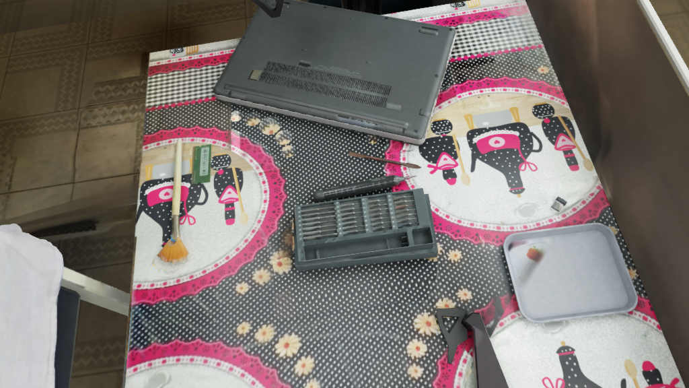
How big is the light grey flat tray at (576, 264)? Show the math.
Actual size ≈ 15.0 cm
Edge pixels: (511, 280), (626, 265)
Size in pixels = sqrt((626 - 511)^2 + (280 - 265)^2) = 116 px
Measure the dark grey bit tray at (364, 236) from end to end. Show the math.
Actual size ≈ 18.1 cm
Edge pixels: (296, 236), (429, 217)
Size in pixels = sqrt((429 - 296)^2 + (236 - 217)^2) = 134 px
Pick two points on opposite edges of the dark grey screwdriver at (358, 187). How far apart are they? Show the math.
Actual size ≈ 13.7 cm
Edge pixels: (312, 197), (404, 178)
Size in pixels = sqrt((404 - 312)^2 + (197 - 178)^2) = 94 px
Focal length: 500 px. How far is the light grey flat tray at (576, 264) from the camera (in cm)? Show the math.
Distance = focal length * actual size / size in pixels = 500 * 15.0 / 116 = 64.7 cm
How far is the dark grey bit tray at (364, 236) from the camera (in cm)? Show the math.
Distance = focal length * actual size / size in pixels = 500 * 18.1 / 134 = 67.5 cm
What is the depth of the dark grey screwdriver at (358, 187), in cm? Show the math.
Distance = focal length * actual size / size in pixels = 500 * 13.7 / 94 = 72.9 cm
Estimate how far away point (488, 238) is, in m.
0.70
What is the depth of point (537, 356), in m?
0.62
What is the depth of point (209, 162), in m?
0.79
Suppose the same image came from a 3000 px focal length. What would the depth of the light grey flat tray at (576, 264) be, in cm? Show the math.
Distance = focal length * actual size / size in pixels = 3000 * 15.0 / 116 = 387.9 cm
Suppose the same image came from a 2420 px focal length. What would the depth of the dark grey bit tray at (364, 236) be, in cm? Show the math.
Distance = focal length * actual size / size in pixels = 2420 * 18.1 / 134 = 326.9 cm
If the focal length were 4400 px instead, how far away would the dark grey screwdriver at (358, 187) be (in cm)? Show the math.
Distance = focal length * actual size / size in pixels = 4400 * 13.7 / 94 = 641.3 cm
